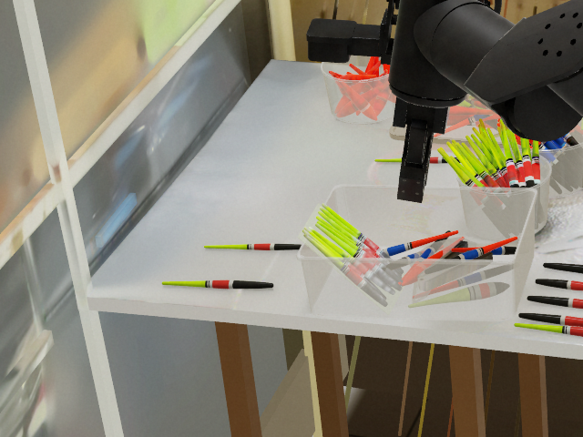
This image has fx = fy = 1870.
In this image, the depth of the yellow-green fishing float seen at (465, 177) is roughly 2.05 m.
In this image, the depth of pixel (351, 228) is roughly 2.00 m.
In this image, the depth of pixel (444, 36) is roughly 1.70 m.
In this image, the depth of pixel (424, 84) is roughly 1.76 m.
In this image, the depth of pixel (341, 249) is roughly 1.96 m.
In this image, the depth of pixel (530, 327) is roughly 1.90 m.
The picture puts pixel (527, 171) at a depth of 2.07 m.
